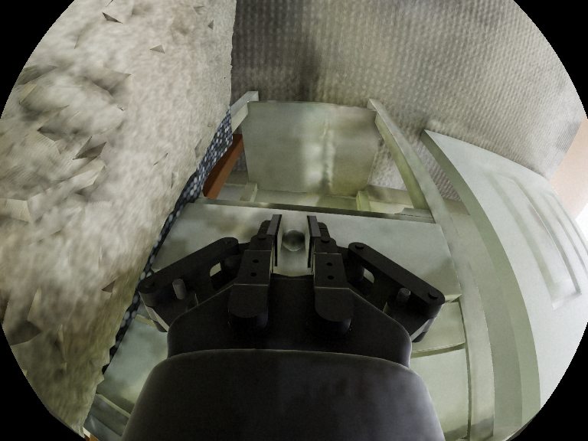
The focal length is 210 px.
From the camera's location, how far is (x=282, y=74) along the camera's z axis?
0.463 meters

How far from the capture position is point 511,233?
0.250m

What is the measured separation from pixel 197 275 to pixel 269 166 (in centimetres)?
51.1

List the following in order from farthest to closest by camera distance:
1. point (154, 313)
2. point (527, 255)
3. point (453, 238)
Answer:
point (527, 255)
point (453, 238)
point (154, 313)

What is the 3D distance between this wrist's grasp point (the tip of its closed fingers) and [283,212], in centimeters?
4.3

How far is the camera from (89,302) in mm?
49

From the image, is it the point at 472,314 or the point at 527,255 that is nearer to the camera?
the point at 472,314

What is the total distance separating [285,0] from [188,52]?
47.5 centimetres

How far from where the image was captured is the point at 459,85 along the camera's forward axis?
38.7 centimetres

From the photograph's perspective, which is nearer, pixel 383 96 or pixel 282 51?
pixel 282 51

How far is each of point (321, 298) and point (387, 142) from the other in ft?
1.250

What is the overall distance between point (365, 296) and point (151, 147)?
0.128 m

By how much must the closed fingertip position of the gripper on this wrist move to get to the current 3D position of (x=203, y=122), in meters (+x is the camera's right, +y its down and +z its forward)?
(-0.065, -0.078, -0.021)

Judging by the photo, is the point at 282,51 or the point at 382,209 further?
the point at 382,209

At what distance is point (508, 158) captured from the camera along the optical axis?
0.496 metres

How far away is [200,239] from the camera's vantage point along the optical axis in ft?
0.567

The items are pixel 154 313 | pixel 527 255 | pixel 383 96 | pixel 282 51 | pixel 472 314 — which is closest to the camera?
pixel 154 313

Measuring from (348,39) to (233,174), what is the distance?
0.546 metres

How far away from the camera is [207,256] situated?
9.5 cm

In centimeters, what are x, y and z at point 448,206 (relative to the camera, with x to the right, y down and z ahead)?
(58.7, -5.4, 66.8)

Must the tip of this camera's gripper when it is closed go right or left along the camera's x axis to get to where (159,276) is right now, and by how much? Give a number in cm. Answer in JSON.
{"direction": "left", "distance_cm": 5.8}

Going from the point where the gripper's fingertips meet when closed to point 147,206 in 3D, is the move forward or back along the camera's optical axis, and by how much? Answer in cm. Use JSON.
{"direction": "back", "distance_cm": 6.7}

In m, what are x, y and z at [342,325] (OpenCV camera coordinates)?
(0.014, 0.030, 0.056)

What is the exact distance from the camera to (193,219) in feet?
0.616

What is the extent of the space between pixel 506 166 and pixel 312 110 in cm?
66.4

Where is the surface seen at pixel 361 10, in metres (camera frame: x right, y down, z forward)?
(0.157, -0.487, 0.307)

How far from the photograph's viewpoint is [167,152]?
0.314 ft
